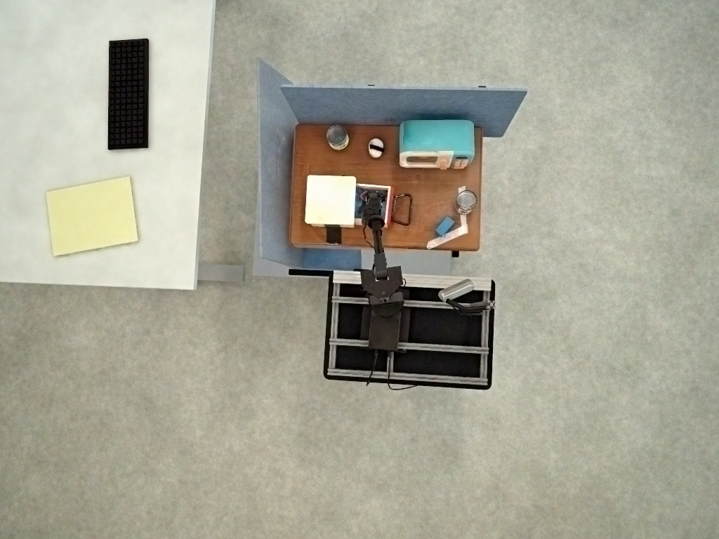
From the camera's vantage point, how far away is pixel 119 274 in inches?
68.69

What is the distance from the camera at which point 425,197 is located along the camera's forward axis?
175.0 centimetres

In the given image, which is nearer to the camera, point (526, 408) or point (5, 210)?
point (5, 210)

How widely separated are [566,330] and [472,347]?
2.695ft

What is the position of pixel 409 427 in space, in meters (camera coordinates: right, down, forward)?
(0.212, 0.664, 2.341)

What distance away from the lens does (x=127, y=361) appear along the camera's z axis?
96.80 inches

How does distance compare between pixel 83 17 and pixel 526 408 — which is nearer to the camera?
pixel 83 17

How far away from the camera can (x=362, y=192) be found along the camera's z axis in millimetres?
1720

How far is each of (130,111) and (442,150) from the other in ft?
3.258

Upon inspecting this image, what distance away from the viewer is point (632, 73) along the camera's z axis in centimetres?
239.0

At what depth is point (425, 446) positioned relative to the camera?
2329 mm

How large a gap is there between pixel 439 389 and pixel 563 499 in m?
0.662

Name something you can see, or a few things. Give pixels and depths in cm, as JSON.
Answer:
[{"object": "white drawer cabinet", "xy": [328, 190], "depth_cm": 167.3}, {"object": "keyboard", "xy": [136, 121], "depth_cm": 176.7}]

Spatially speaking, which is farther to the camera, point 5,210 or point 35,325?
point 35,325

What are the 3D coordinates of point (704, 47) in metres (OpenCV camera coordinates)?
(1.476, -0.950, 2.375)

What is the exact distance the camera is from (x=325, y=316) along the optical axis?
2407 millimetres

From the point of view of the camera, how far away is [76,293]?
2503 mm

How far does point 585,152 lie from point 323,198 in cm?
132.0
